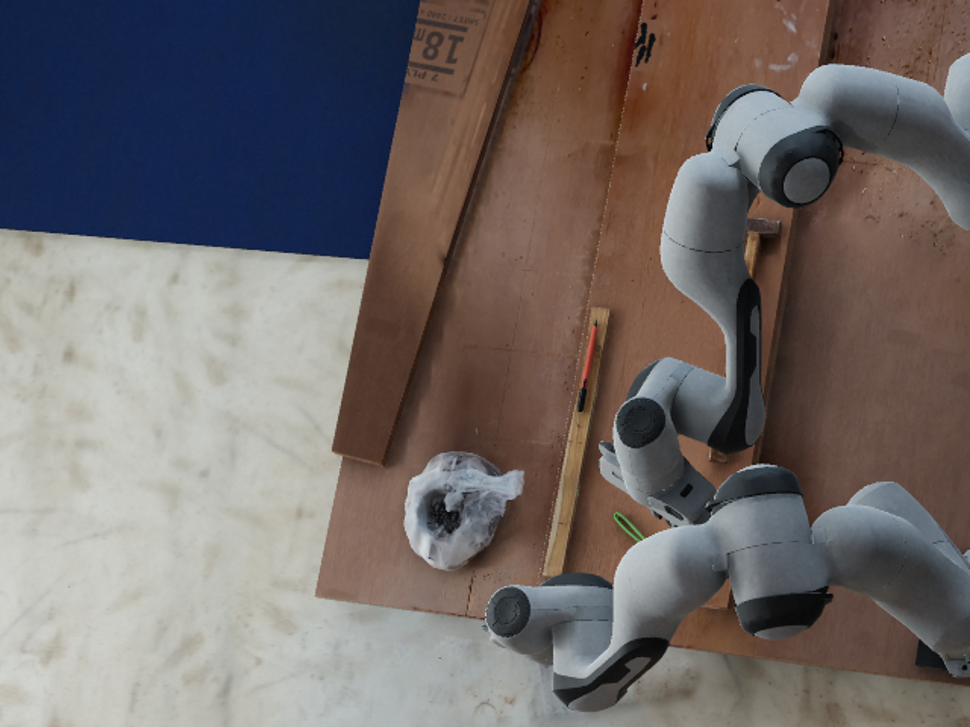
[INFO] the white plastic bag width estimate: 0.16 m.
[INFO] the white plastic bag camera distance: 4.57 m.
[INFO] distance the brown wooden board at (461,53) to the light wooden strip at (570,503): 0.79 m.
